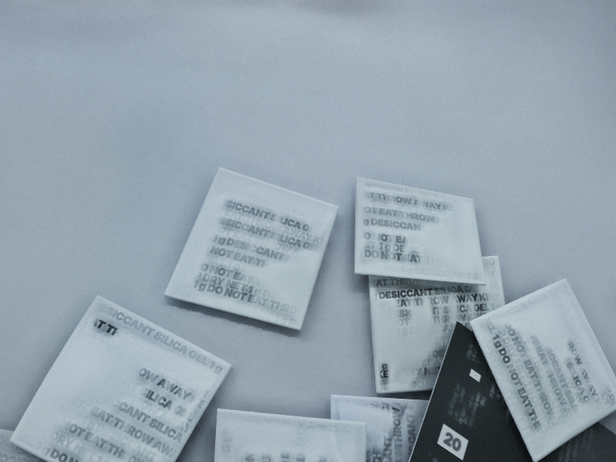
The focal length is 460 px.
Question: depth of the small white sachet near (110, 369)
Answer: 117mm.

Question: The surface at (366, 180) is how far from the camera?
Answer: 143mm.

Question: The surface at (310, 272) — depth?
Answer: 132mm.

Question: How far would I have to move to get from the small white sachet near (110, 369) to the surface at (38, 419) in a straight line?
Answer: 19mm.

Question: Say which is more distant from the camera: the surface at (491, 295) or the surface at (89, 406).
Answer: The surface at (491, 295).

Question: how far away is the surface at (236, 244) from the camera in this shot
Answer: 130mm.

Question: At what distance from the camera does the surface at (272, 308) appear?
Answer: 129mm.

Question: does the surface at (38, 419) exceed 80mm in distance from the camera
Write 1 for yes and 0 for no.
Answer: 1

